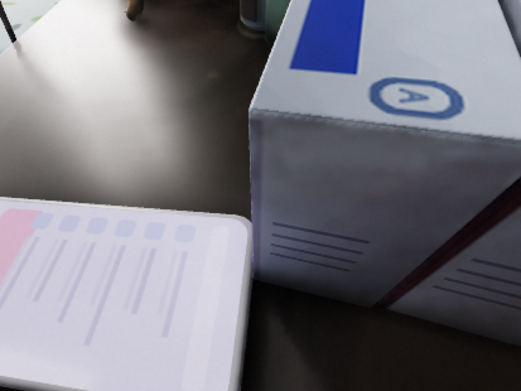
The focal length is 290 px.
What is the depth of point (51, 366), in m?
0.097
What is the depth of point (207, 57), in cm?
20.9
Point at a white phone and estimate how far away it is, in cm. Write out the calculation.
Pixel: (33, 294)
Endpoints: (27, 390), (47, 200)
Apparent size = √((47 − 27)² + (390 − 200)²) = 191 px
True size ≈ 7.7 cm
Distance from the camera = focal length × true size / apparent size = 290 × 7.7 / 191 = 11.7 cm
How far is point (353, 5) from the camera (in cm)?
6.7
